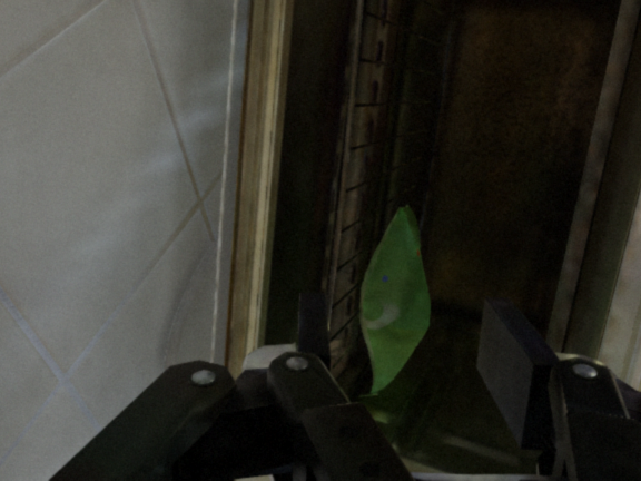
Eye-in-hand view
[request] Compute the depth of the green snack pack located at [407, 316] in camera coordinates. Use m.
[reply] About 0.322 m from the camera.
[request] Work out how far the oven rack located at [339, 213] is from the camera's viewpoint. Use m.
[reply] Its depth is about 0.287 m.
[request] Please report the distance between the lens and the surface at [609, 68]. Use m.
[reply] 0.321 m, roughly.
[request] What's the distance from my viewpoint to the surface at [534, 471] in m?
[reply] Close to 0.314 m.
